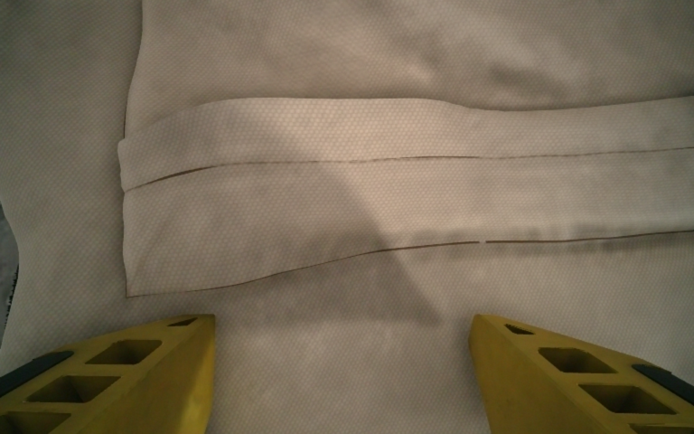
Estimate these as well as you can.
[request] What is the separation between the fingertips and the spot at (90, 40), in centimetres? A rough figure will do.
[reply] 12
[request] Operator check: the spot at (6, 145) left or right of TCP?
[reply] left
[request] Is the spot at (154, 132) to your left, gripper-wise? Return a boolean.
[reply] true
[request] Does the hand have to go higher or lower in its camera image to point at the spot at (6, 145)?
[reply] up
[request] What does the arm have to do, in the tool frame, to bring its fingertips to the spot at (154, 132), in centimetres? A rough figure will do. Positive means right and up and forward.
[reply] [-5, 6, 1]
